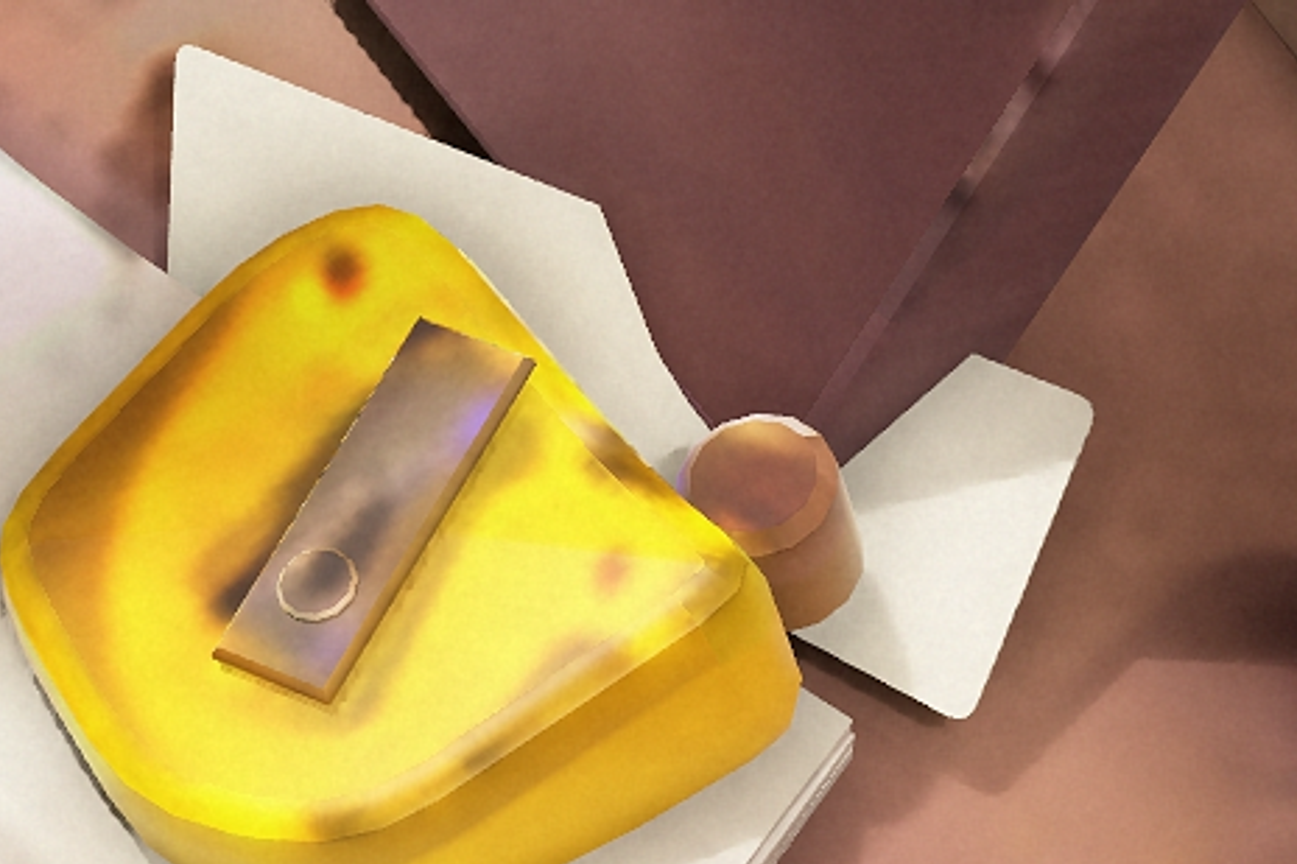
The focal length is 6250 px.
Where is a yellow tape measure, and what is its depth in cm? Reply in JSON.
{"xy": [468, 694], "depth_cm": 51.3}
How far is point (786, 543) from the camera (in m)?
0.519
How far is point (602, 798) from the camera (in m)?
0.522
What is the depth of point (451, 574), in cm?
51.9
